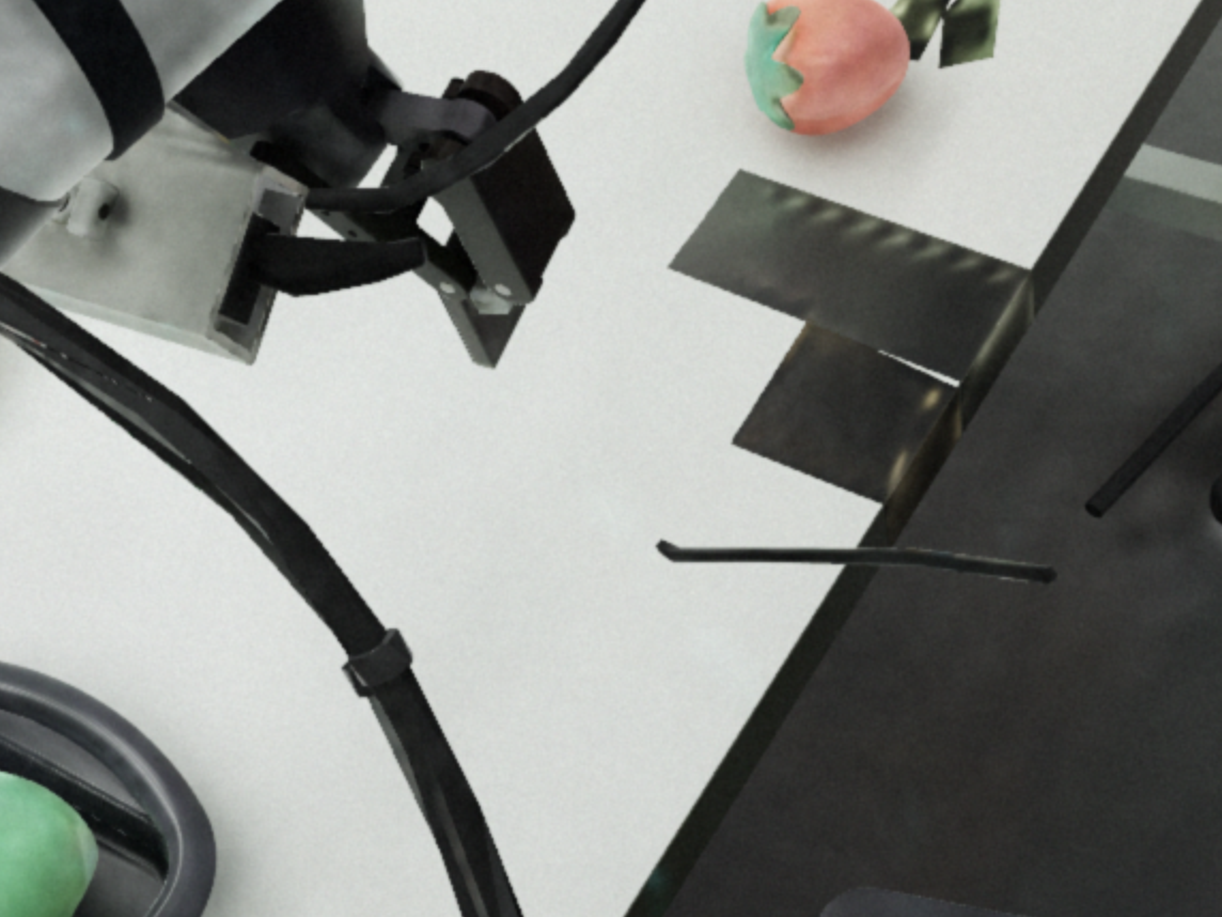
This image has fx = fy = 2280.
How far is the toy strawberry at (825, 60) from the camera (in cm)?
73.7
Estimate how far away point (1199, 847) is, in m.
1.372
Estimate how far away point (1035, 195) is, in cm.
74.1
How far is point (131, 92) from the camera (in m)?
0.344
